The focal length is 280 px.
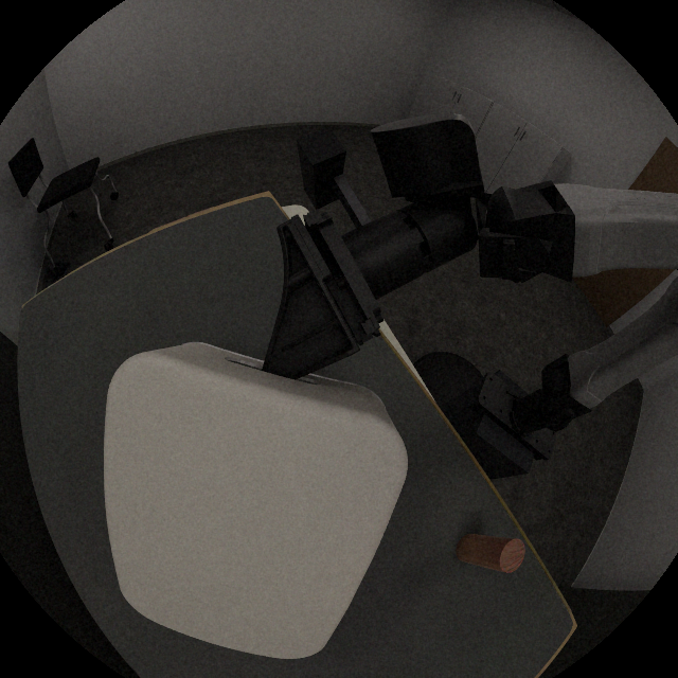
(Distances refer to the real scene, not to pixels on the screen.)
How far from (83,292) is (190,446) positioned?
1.528 ft

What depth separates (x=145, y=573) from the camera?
11.9 cm

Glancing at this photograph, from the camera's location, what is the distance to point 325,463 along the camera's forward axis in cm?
13.7

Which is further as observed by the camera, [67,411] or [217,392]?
[67,411]

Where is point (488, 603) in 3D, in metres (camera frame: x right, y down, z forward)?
(0.226, 0.398, 0.233)

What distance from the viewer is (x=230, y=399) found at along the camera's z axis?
0.439ft

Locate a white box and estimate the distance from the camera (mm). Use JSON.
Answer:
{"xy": [224, 529], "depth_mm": 129}

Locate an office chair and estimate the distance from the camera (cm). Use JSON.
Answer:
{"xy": [74, 180], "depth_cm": 92.5}

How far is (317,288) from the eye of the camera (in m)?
0.191

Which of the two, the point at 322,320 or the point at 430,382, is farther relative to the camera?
the point at 430,382

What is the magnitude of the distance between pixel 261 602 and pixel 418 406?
31.7cm

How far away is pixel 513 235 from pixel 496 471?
44.7 centimetres

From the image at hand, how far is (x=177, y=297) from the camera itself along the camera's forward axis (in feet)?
1.264

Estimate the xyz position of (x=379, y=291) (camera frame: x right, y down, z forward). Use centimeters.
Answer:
(2.9, -3.4, 19.5)

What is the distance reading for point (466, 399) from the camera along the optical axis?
1.656 ft

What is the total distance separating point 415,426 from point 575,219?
31.7 cm

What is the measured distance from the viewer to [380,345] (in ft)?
1.363

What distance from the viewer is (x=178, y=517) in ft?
0.415

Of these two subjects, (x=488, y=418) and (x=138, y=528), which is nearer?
(x=138, y=528)

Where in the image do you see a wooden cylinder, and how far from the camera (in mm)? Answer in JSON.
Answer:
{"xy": [502, 549], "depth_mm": 208}
